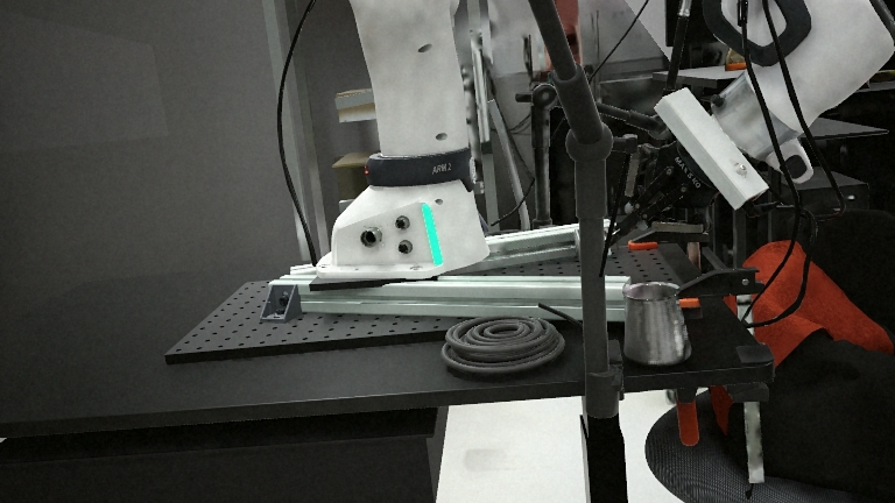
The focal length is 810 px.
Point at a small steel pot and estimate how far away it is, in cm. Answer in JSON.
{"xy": [652, 304], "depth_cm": 74.8}
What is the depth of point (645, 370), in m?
0.757
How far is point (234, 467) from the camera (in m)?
0.853
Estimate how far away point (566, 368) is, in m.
0.785
